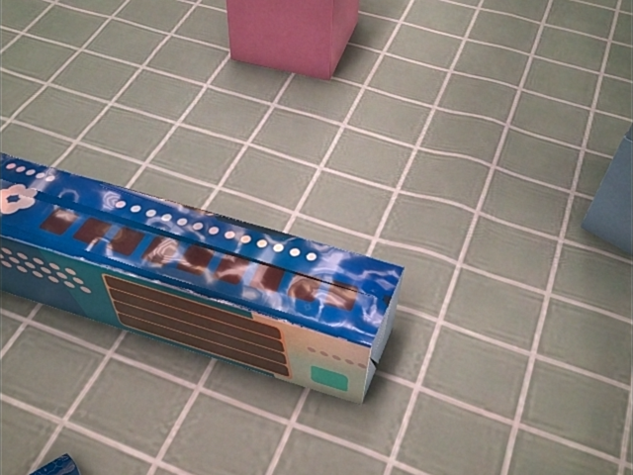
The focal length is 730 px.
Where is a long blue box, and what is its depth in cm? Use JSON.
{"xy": [210, 264], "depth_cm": 32.3}
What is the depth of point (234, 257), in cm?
32.6
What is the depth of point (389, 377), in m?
0.348
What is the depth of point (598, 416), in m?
0.340
